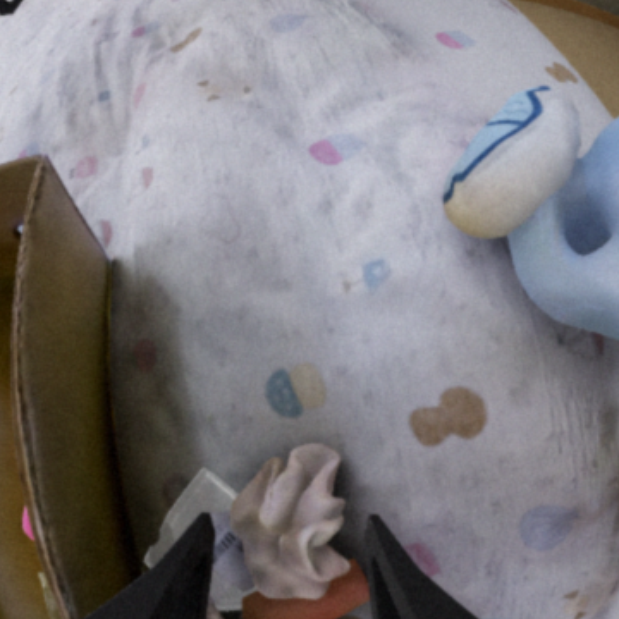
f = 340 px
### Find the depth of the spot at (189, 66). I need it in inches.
6.2 in

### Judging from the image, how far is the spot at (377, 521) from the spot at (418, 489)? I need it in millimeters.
28 mm

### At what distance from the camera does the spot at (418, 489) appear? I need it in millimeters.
115 mm

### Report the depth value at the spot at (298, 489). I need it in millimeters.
103 mm

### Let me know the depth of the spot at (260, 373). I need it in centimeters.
13.3 cm

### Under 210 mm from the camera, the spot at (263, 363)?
Yes

